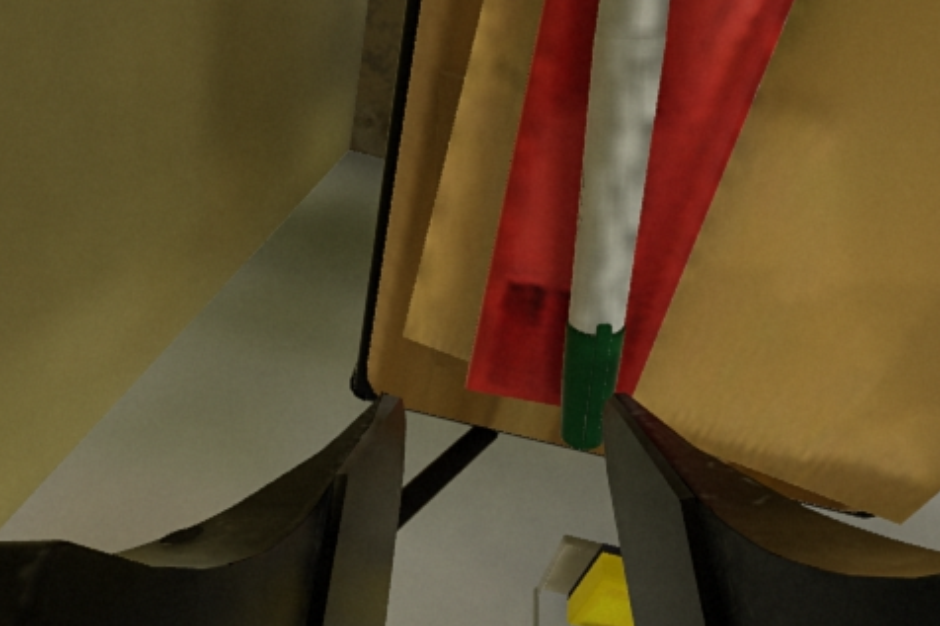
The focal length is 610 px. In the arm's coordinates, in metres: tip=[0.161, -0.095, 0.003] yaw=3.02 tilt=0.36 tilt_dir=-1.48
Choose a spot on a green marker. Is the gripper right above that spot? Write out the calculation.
Green marker: at (636, 48)
Spot straight below the gripper: (509, 287)
Offset right in the picture ≈ 0.028 m
Offset up in the picture ≈ 0.067 m
Picture right, in the arm's axes = (cos(yaw), sin(yaw)) = (cos(3.02), sin(3.02)) = (-0.993, 0.121)
Picture up, in the arm's axes = (-sin(yaw), cos(yaw)) = (-0.121, -0.993)
Move = offset right · picture right + offset up · picture up = 0.028 · (-0.993, 0.121) + 0.067 · (-0.121, -0.993) = (-0.036, -0.063) m
Target = tip + move = (0.161, -0.095) + (-0.036, -0.063) = (0.125, -0.158) m
Length of the move = √((-0.036)² + (-0.063)²) = 0.073 m
Lined up (within 0.02 m)? 0.073 ≥ 0.02, so no
